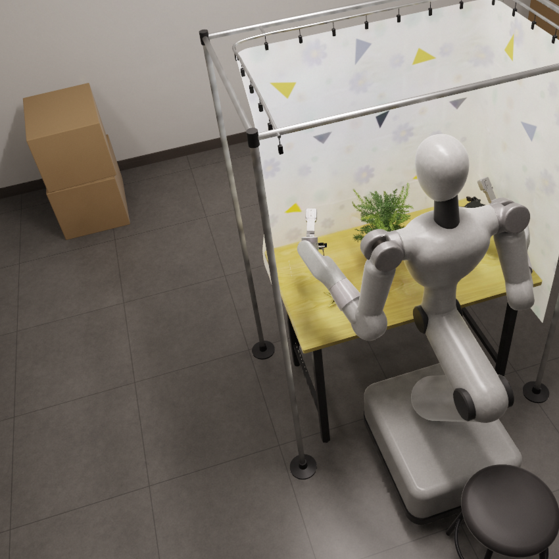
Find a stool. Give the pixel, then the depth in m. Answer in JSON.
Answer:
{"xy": [504, 525], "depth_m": 2.168}

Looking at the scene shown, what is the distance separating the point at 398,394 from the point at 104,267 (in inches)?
82.32

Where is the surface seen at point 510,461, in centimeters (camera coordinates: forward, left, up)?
(252.3, -89.4, -70.5)

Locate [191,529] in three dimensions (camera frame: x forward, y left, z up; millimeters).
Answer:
(2775, 368, -1041)

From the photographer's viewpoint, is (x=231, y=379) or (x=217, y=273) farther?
(x=217, y=273)

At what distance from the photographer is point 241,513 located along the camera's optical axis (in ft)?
9.183

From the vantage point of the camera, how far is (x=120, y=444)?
10.198 ft

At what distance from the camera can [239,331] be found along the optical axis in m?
3.541

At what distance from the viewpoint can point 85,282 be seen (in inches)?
155.68

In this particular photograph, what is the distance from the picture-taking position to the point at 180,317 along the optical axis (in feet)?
12.015

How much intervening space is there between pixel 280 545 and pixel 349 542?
279 mm

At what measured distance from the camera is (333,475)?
113.24 inches

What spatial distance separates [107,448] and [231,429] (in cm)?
58.2

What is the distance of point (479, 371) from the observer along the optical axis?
2.137 m

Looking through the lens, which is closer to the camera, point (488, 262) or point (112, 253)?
point (488, 262)

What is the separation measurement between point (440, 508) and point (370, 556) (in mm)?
338

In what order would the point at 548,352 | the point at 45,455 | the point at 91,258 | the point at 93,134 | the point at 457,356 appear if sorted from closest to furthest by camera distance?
the point at 457,356 → the point at 548,352 → the point at 45,455 → the point at 93,134 → the point at 91,258

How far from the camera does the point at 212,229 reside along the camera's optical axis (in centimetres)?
419.1
